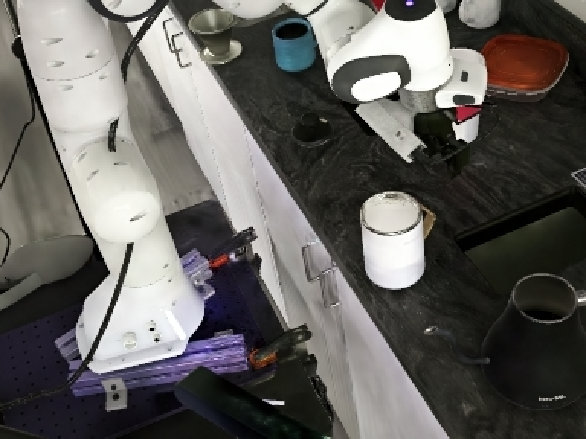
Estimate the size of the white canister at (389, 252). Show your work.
Actual size ≈ 15.3 cm
Edge pixels: (382, 286), (402, 192)
Size in pixels = √((402 - 382)² + (286 - 192)²) = 96 px
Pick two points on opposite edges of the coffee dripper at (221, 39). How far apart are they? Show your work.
Actual size ≈ 12.4 cm
Edge pixels: (211, 7), (229, 60)
Size in pixels = √((229 - 211)² + (60 - 7)²) = 56 px
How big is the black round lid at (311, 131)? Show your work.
Actual size ≈ 6.1 cm
Edge pixels: (300, 120), (323, 143)
Size in pixels = √((323 - 300)² + (143 - 120)²) = 33 px
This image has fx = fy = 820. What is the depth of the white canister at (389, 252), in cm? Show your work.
Depth = focal length × actual size / size in pixels = 820 × 15.3 / 96 = 130.7 cm
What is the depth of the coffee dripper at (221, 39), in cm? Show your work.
Depth = focal length × actual size / size in pixels = 820 × 12.4 / 56 = 181.6 cm
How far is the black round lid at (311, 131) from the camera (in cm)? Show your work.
Depth = focal length × actual size / size in pixels = 820 × 6.1 / 33 = 151.6 cm
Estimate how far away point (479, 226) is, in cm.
136.4
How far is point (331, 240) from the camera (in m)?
1.390
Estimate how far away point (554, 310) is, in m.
1.154
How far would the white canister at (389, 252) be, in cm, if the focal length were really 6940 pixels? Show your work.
Depth = focal length × actual size / size in pixels = 6940 × 15.3 / 96 = 1106.1 cm
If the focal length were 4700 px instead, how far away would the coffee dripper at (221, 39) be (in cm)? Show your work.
Depth = focal length × actual size / size in pixels = 4700 × 12.4 / 56 = 1040.7 cm
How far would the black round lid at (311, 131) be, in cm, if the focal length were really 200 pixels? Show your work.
Depth = focal length × actual size / size in pixels = 200 × 6.1 / 33 = 37.0 cm
